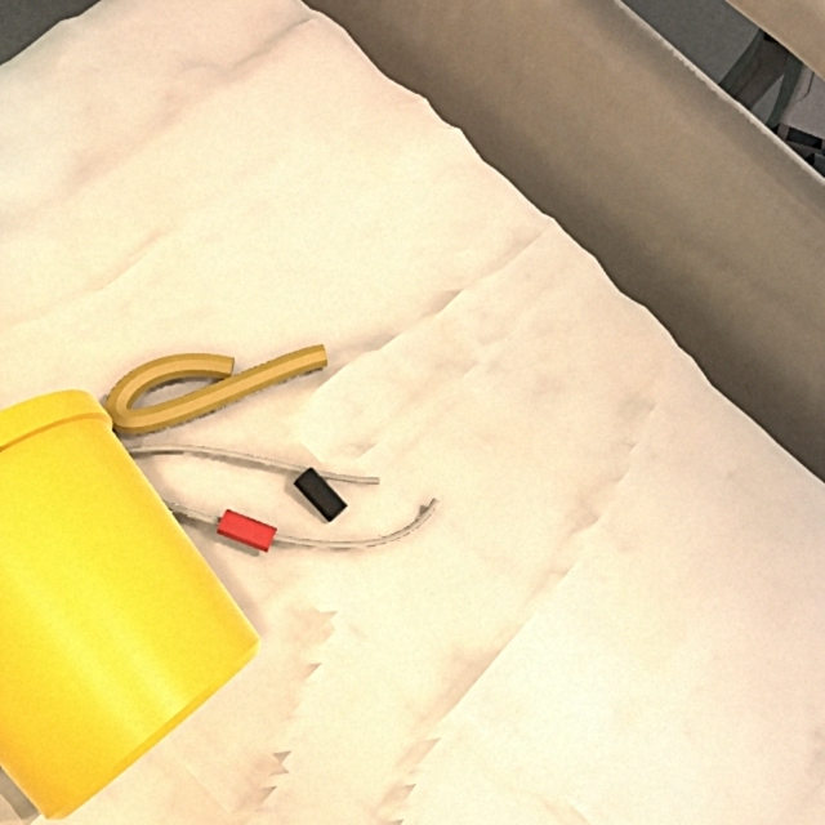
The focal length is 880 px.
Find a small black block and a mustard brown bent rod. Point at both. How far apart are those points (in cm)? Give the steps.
Small black block: at (326, 503), depth ~ 47.2 cm
Mustard brown bent rod: at (179, 368), depth ~ 48.0 cm
Offset in the image plane ~ 10.9 cm
Depth offset = 48.0 - 47.2 = 0.8 cm
Total distance = sqrt(offset in the image plane**2 + depth offset**2) = sqrt(10.9**2 + 0.8**2) = 10.9 cm
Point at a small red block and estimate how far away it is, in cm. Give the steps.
Position in the image: (227, 526)
Opposite edges: (220, 520), (271, 540)
Apparent size = sqrt((271 - 220)**2 + (540 - 520)**2) = 55 px
Physical size ~ 2.9 cm
Depth = focal length * physical size / apparent size = 880 * 2.9 / 55 = 46.4 cm
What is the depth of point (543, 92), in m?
0.579
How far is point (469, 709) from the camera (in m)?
0.458
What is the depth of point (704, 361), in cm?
64.3
